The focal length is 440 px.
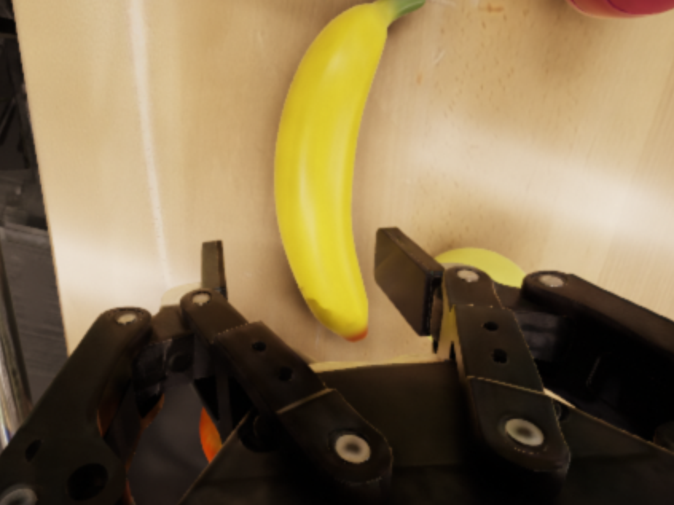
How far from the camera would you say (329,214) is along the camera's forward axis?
0.206 meters

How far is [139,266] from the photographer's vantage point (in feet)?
0.736

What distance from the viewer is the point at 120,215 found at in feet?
0.688

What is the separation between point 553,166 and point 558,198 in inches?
0.80

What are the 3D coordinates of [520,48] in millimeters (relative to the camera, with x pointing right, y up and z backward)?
(86, 103, -242)

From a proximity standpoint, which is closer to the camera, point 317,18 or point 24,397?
point 317,18

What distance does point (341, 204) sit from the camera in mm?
207

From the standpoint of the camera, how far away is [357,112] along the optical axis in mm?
193

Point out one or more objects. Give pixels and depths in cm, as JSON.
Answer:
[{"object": "yellow banana", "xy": [324, 93], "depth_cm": 18.3}]

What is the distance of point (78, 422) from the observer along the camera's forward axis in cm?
6.9

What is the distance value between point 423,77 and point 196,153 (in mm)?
120

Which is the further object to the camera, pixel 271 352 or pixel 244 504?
pixel 271 352

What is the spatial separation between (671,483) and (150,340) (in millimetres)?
93

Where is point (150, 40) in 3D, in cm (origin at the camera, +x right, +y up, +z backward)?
(-8.7, 9.9, -18.3)

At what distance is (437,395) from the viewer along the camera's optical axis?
0.088 metres

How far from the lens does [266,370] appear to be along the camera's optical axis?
3.17 inches

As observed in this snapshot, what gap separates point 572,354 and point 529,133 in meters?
0.174
